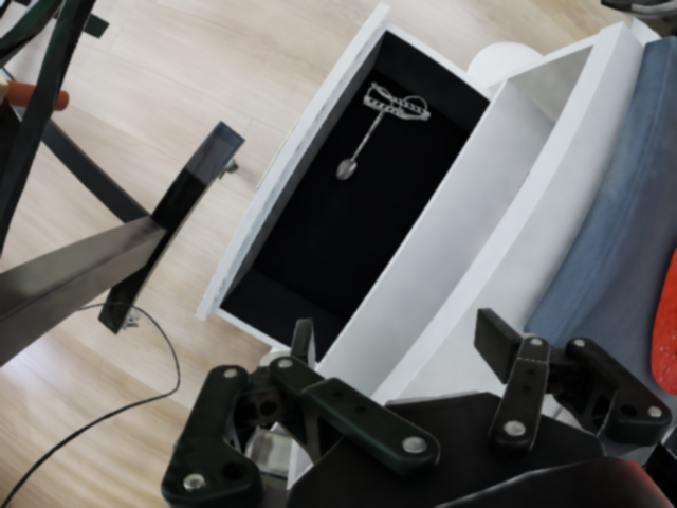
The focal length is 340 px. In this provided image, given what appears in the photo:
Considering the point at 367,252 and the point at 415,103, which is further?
the point at 367,252

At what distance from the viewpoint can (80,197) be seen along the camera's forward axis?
0.770 metres

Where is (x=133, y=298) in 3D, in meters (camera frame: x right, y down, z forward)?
(-0.499, 0.110, 0.721)

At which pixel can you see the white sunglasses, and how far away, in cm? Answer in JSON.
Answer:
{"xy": [413, 111], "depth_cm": 58.2}

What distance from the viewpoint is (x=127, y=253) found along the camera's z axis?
52.4 cm

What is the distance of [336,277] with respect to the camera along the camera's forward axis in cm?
67.9

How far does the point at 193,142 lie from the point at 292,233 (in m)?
0.366

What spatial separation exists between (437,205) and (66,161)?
2.714 ft

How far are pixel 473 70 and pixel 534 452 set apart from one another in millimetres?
861

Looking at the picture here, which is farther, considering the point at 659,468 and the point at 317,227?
the point at 317,227

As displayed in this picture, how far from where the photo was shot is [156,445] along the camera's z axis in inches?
39.52

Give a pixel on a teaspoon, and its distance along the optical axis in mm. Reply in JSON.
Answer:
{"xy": [346, 171], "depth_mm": 615}

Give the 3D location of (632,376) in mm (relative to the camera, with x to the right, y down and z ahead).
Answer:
(99, 41, 79)

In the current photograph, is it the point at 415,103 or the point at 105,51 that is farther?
the point at 105,51

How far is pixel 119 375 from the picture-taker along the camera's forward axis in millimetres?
920

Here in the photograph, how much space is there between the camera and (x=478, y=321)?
0.154 metres

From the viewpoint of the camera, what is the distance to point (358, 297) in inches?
27.20

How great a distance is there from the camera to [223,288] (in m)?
0.476

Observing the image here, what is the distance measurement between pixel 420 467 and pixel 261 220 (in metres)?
0.416
